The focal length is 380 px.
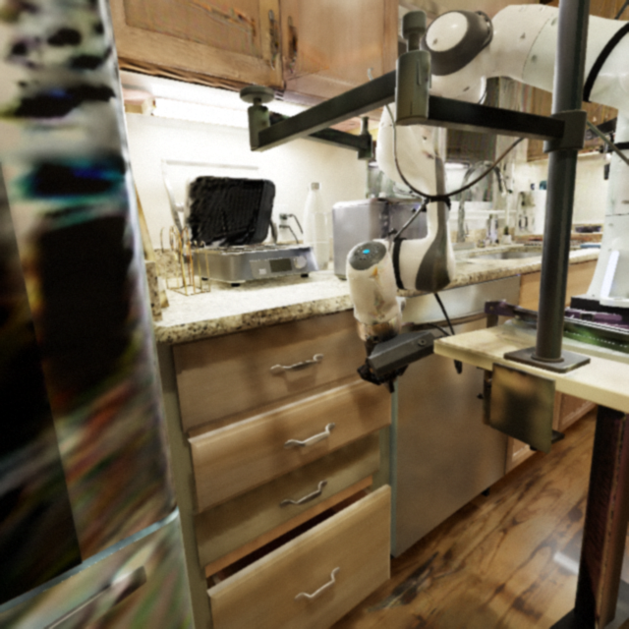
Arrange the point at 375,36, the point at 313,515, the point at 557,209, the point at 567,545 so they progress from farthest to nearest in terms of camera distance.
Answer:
1. the point at 567,545
2. the point at 375,36
3. the point at 313,515
4. the point at 557,209

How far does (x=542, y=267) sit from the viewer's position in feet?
1.56

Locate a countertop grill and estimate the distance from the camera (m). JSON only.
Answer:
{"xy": [239, 210], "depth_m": 1.168}

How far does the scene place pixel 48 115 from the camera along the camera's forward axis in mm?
360

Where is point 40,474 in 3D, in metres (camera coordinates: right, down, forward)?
(-0.280, 0.164, 0.390)

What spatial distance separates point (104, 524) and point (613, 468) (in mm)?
969

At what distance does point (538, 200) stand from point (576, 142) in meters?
2.04

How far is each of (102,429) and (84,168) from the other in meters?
0.28

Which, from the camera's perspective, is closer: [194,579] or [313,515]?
[194,579]

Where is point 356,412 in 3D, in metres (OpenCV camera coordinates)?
(0.093, 0.218, 0.846)

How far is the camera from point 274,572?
778 mm

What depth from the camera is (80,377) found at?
40.6cm

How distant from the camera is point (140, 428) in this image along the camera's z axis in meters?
0.46

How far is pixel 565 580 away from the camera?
1131mm

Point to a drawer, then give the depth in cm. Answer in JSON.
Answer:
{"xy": [316, 433], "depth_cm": 78.7}

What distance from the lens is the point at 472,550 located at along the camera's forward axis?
1.24 metres

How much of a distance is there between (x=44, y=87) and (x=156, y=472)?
43.1 cm

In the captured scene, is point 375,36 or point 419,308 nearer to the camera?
point 419,308

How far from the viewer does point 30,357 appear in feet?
1.22
